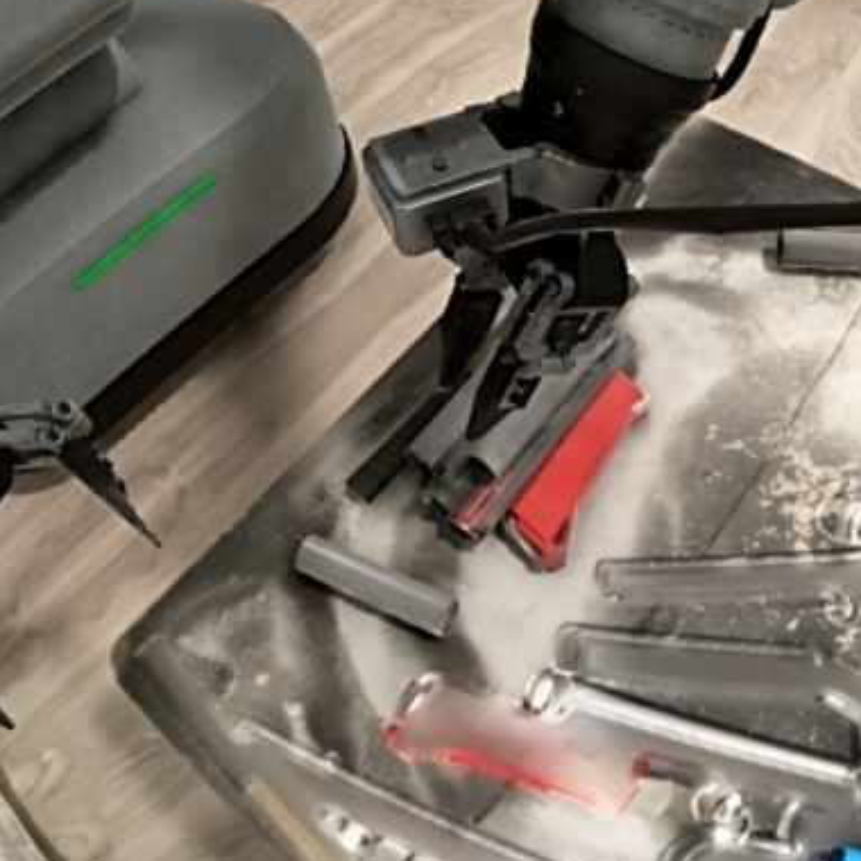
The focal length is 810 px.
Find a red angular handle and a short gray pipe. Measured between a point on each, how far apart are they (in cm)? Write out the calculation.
Red angular handle: pixel (542, 497), depth ≈ 42.3 cm
Short gray pipe: pixel (343, 574), depth ≈ 42.1 cm
Offset in the image plane ≈ 11.4 cm
Depth offset = 42.3 - 42.1 = 0.2 cm
Distance = √(offset in the image plane² + depth offset²) = √(11.4² + 0.2²) = 11.4 cm
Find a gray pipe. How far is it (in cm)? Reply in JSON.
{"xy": [483, 504], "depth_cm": 42.6}
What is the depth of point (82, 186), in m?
0.681
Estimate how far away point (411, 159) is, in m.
0.273
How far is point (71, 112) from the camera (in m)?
0.701
